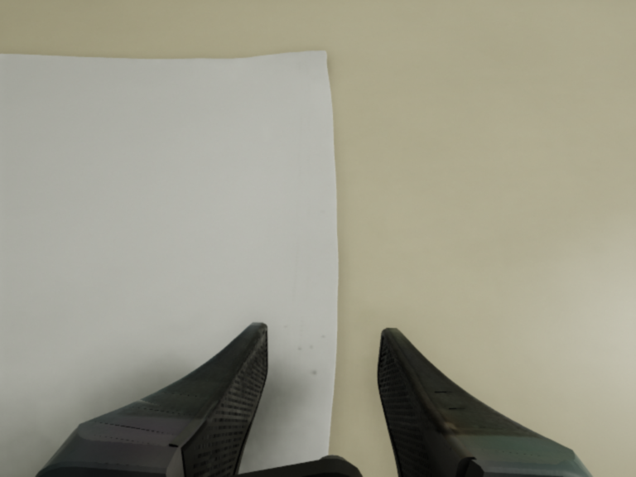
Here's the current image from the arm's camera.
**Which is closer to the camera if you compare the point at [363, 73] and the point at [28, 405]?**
the point at [28, 405]

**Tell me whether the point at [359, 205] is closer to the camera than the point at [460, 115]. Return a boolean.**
true

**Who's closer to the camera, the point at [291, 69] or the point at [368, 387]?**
the point at [368, 387]

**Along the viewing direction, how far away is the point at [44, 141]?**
approx. 22.6 cm

